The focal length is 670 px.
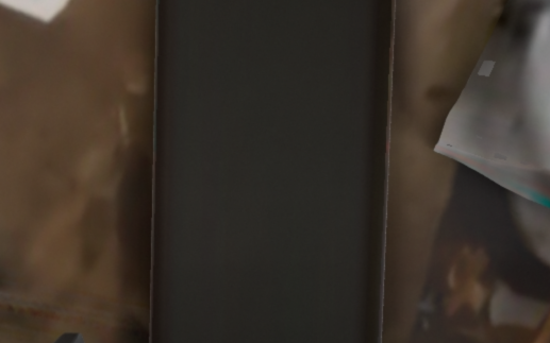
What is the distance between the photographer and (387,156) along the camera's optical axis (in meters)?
0.225

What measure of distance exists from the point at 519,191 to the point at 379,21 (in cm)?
7.7

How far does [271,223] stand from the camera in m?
0.226

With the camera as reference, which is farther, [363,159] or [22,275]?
[22,275]

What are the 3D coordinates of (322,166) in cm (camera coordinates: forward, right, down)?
(22.3, 1.6, -0.2)

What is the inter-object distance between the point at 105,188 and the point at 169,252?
3.5cm

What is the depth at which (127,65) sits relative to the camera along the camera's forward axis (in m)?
0.238

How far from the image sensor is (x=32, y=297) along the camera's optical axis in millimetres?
246

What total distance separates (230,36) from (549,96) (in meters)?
0.105

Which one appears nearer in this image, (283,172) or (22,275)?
(283,172)

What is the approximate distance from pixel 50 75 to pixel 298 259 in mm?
109

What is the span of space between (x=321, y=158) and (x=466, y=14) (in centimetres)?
7.3

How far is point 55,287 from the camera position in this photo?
0.245m

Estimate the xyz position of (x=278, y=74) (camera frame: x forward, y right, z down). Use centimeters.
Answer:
(22.2, 0.1, -3.2)

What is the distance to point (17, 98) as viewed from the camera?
241 mm

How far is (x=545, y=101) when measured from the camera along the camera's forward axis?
0.687 ft

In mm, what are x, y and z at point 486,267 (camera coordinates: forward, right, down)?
(236, 76, 34)

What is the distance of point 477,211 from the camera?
235 millimetres

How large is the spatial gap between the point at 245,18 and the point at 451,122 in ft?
0.252

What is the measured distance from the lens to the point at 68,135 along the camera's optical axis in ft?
0.790
